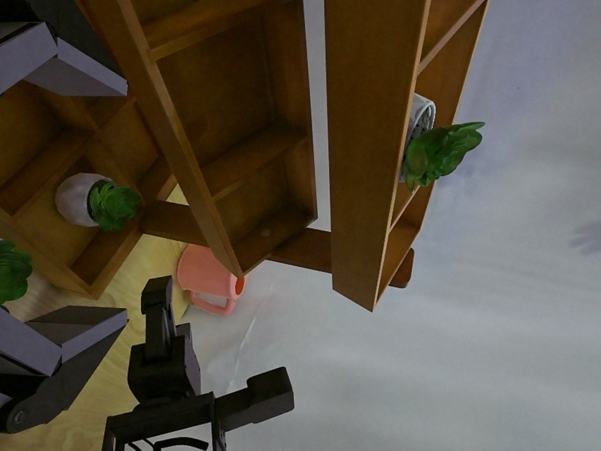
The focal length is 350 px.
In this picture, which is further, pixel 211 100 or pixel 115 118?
pixel 115 118

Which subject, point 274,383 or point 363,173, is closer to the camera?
point 363,173

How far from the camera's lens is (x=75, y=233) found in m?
0.441

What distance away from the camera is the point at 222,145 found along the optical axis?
1.125 feet

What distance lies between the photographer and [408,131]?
21.8 centimetres

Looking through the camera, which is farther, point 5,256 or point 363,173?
point 5,256

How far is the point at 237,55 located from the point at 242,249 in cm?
22.3

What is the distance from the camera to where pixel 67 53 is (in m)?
0.106

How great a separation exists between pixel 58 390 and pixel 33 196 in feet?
0.993

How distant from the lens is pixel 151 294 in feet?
1.228

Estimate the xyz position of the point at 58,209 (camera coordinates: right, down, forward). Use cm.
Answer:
(-28.6, -1.9, 41.1)

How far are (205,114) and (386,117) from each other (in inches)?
7.06

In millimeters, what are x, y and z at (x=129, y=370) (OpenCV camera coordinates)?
(-166, 140, 338)

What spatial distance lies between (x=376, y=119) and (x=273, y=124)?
7.53 inches

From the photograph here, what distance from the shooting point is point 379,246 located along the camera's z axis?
285 mm

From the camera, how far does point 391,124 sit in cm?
19.7

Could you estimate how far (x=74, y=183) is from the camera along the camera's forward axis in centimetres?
39.6

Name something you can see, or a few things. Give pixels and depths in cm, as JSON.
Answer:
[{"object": "green succulent", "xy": [113, 205], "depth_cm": 41.0}]
